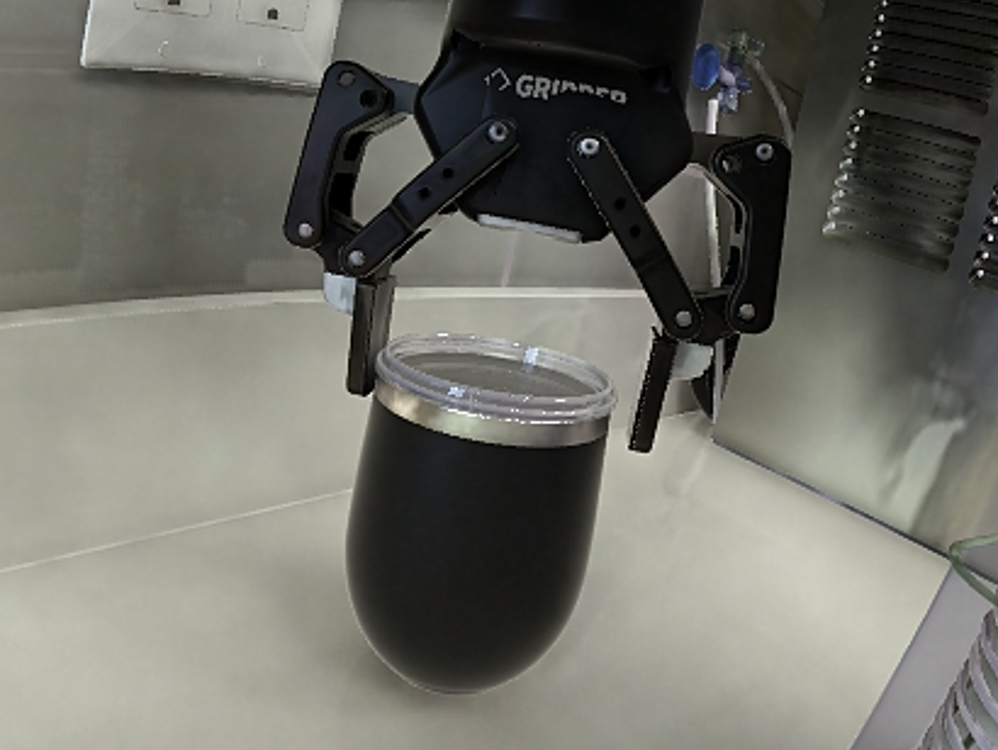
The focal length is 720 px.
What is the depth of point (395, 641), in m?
0.226
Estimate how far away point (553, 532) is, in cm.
21.6
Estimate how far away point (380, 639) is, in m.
0.231
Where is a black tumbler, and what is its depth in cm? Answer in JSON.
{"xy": [473, 539], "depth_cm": 20.6}
